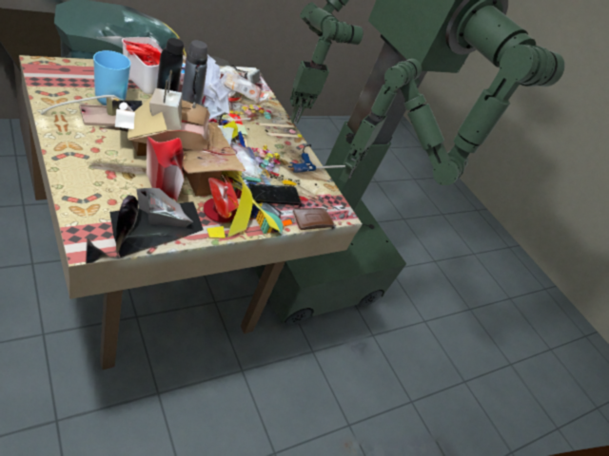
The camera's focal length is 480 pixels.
**Question:** Measure the shallow pinkish tray at <94, 113> to pixel <342, 45>, straight line.
**Answer:** I get 7 ft.

**Question:** In terms of distance to the camera, which is greater: pixel <156, 200> or the shallow pinkish tray at <94, 113>?
**Answer:** The shallow pinkish tray at <94, 113>, I'd say.

**Question:** pixel <540, 93> or the flat cardboard sheet at <198, 163> nearer to camera
**Answer:** The nearer one is the flat cardboard sheet at <198, 163>.

**Question:** I'm wondering how far pixel <146, 9> is from the flat cardboard sheet at <198, 163>.
**Answer:** I'd say 5 ft.

